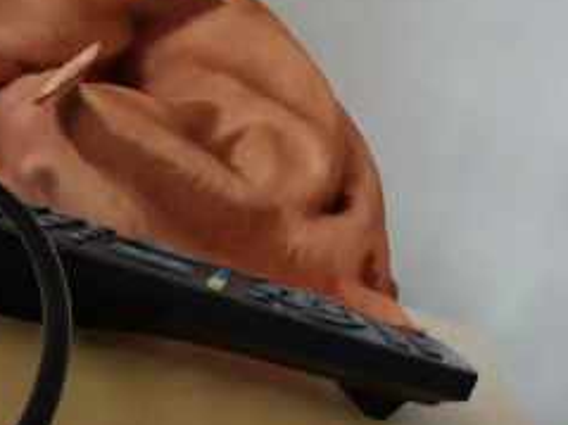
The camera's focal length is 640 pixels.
Between the surface at (509,15) and the surface at (341,184), how far is it? 38.4 centimetres.
Between the surface at (371,414) and the surface at (250,402), how far is it? 3.7 centimetres.
Between the surface at (326,423) and the surface at (229,200), how far is it? 9.7 centimetres.
Quick one: depth of the surface at (341,184)? 28.1 centimetres.
Please report the distance between the lens and the surface at (229,200). 23.3 centimetres.
Verify: the surface at (326,423) has smaller depth from the camera than the surface at (457,238). Yes.
The surface at (371,414) closer than the surface at (509,15)? Yes.
